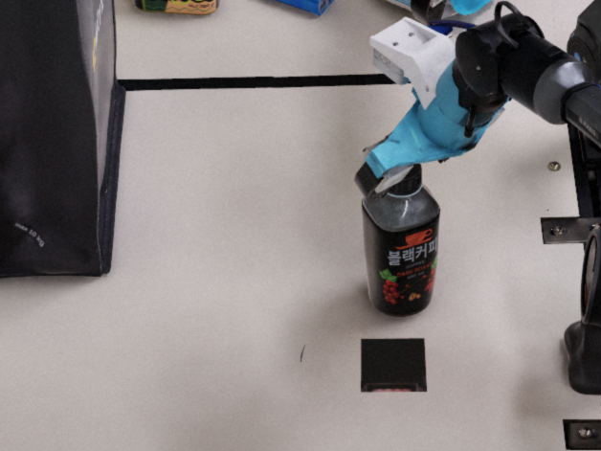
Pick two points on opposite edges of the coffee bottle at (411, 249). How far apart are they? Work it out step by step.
True span ≈ 7.2 cm
Opposite edges: (363, 249), (438, 249)
Apparent span = 438 - 363 = 75 px
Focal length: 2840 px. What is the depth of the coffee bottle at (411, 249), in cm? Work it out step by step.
Distance = focal length · true span / apparent span = 2840 · 7.2 / 75 = 272.6 cm
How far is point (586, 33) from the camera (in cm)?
280.0
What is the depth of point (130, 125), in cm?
294.6
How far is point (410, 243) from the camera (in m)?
2.65
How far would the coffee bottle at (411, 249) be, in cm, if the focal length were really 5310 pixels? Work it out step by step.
Distance = focal length · true span / apparent span = 5310 · 7.2 / 75 = 509.8 cm
